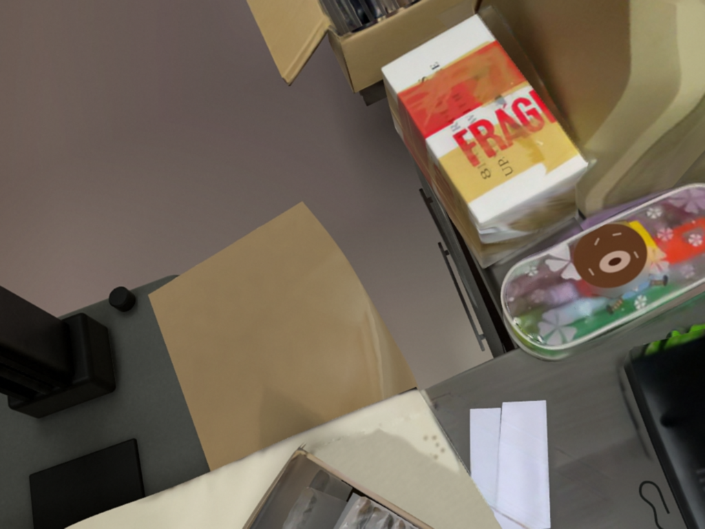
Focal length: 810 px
Input: What distance separates the folded white paper at pixel (497, 474) from the camera (cm)?
Output: Roughly 66.1 cm.
Input: What distance is the clear pencil case at pixel (633, 262) from the camera at (cm)?
Output: That's 65.5 cm.
Input: In terms of distance to the camera, which is greater: the spot at (186, 279) or the spot at (527, 445)?
Output: My answer is the spot at (186, 279).
Input: Which one is closer to the lens, the spot at (483, 299) or the spot at (690, 457), in this image?
Output: The spot at (690, 457) is closer to the camera.
Input: distance camera the spot at (660, 386)
(Unit: cm)
Output: It's roughly 62.4 cm from the lens.
Input: What depth does the camera see the spot at (597, 233) at (cm)?
Output: Its depth is about 66.8 cm.
